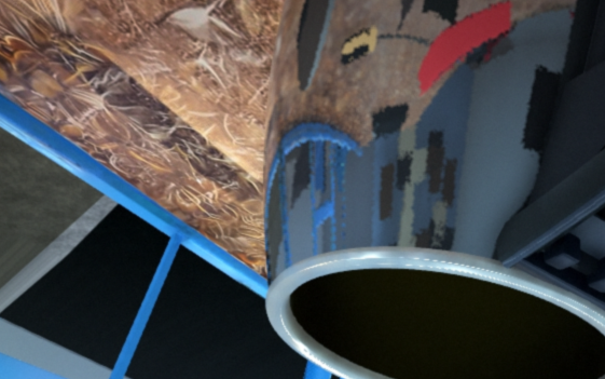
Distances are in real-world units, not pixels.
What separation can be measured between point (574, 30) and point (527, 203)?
4.6 centimetres

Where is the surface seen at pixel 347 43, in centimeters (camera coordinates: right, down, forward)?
(1.2, -3.9, 15.6)

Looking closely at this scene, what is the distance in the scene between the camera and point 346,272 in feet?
0.732

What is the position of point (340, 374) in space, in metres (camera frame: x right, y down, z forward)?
(0.013, 0.063, 0.198)

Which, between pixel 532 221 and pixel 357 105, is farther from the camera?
pixel 357 105

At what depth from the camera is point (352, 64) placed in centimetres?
15.2

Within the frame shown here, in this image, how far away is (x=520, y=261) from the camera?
0.385 feet

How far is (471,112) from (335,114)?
0.035 meters

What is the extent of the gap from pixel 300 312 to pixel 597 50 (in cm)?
11.3

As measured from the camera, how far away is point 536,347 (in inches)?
7.73

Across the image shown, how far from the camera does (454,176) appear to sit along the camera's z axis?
129 mm

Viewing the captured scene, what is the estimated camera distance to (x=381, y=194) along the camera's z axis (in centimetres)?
13.4

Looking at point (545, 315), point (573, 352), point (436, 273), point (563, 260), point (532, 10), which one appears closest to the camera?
point (563, 260)

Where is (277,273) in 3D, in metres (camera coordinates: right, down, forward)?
(-0.007, 0.023, 0.157)

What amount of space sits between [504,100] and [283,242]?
0.066 m

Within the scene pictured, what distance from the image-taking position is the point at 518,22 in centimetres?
13.9

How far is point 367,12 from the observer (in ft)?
0.513

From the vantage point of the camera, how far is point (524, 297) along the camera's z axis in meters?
0.217

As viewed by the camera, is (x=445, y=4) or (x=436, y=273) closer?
(x=445, y=4)

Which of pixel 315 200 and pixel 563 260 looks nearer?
pixel 563 260

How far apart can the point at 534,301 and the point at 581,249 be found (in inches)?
3.98

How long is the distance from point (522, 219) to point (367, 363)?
0.334ft

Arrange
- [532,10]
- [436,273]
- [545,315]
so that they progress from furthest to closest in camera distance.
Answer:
[436,273], [545,315], [532,10]
